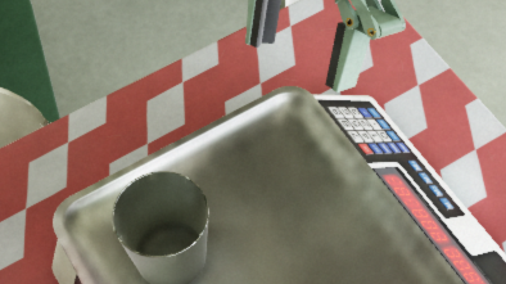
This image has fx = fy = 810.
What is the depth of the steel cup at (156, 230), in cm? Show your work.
Actual size ≈ 6.6 cm
Endpoints: (114, 230), (207, 230)
Apparent size = 207 − 114 = 93 px
Depth = focal length × actual size / apparent size = 810 × 6.6 / 93 = 57.5 cm
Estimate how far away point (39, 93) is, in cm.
160.1
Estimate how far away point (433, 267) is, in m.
0.609
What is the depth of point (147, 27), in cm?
182.3
